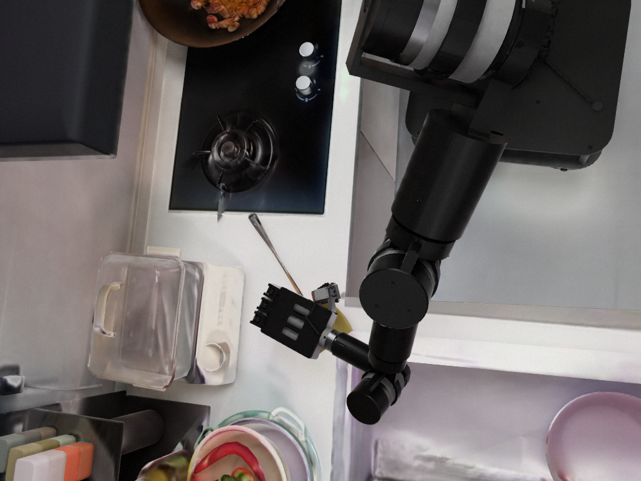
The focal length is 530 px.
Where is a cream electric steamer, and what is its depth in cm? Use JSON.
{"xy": [216, 359], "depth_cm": 125.5}
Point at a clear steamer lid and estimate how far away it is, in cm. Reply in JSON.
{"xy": [119, 352], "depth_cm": 110.3}
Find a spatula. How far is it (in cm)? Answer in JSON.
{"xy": [263, 233], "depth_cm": 132.0}
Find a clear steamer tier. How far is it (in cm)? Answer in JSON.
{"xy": [182, 333], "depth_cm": 117.7}
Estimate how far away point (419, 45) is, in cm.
56.8
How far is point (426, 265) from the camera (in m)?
0.754
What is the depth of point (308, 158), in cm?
133.8
